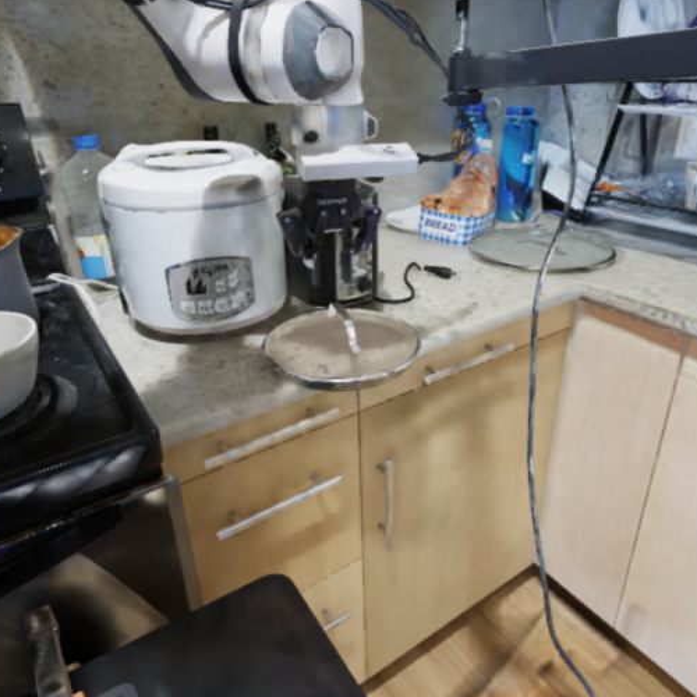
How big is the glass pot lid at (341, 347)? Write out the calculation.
True span ~ 22.5 cm
Endpoints: (262, 347), (420, 347)
Span in the image = 420 - 262 = 158 px
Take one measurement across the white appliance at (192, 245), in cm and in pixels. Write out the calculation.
True span ~ 28.6 cm
Endpoints: (189, 140), (195, 334)
Span in the image = sqrt((195 - 189)**2 + (334 - 140)**2) = 194 px
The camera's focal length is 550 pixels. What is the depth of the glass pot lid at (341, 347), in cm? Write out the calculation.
Depth = focal length * true span / span in the image = 550 * 22.5 / 158 = 78.3 cm
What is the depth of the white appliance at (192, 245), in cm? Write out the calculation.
Depth = focal length * true span / span in the image = 550 * 28.6 / 194 = 81.1 cm
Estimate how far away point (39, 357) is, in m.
0.710
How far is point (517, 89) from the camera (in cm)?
158.9
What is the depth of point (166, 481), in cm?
55.4
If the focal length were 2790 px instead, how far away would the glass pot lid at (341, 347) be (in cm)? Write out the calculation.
Depth = focal length * true span / span in the image = 2790 * 22.5 / 158 = 397.3 cm
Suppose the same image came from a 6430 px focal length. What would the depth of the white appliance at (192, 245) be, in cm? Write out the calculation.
Depth = focal length * true span / span in the image = 6430 * 28.6 / 194 = 947.9 cm
